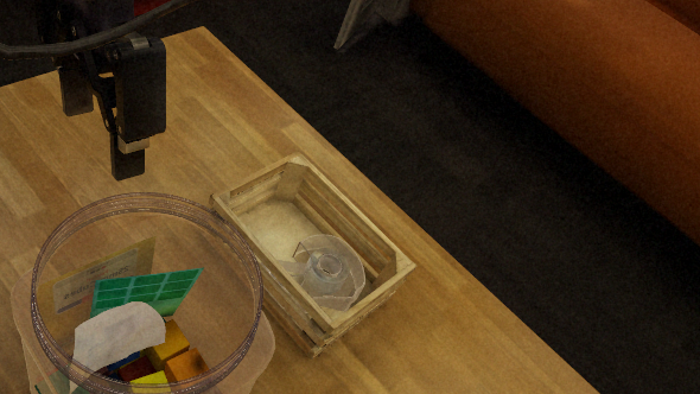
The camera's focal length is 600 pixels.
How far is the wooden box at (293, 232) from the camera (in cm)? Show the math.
True size ~ 16.4 cm
Endpoints: (245, 177), (367, 316)
Apparent size = sqrt((367 - 245)**2 + (316 - 177)**2) = 185 px
Depth = focal length * true size / apparent size = 600 * 16.4 / 185 = 53.2 cm
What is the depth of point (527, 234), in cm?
174.4
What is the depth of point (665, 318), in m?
1.67
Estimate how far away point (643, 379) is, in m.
1.52
